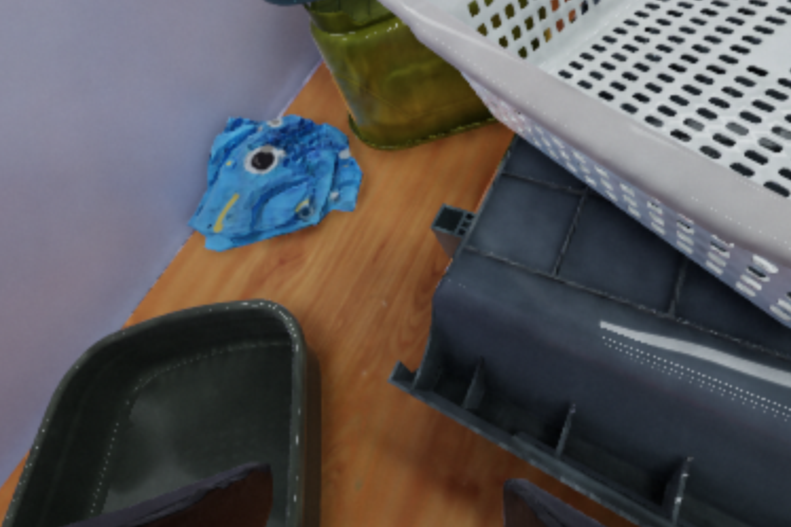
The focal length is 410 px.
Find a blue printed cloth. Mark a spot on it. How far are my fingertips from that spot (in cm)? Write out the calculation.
Where the fingertips would meet: at (385, 465), depth ≈ 9.7 cm
Blue printed cloth: at (252, 202), depth ≈ 49.8 cm
Ahead = object depth − fingertip depth = 49.8 − 9.7 = 40.1 cm
Right of the fingertips ≈ -20.1 cm
Down from the fingertips ≈ -6.7 cm
Straight-line distance = √(ahead² + right² + down²) = √(40.1² + (-20.1)² + (-6.7)²) = 45.4 cm
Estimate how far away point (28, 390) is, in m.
0.44
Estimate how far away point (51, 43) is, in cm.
39.3
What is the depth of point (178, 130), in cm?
51.5
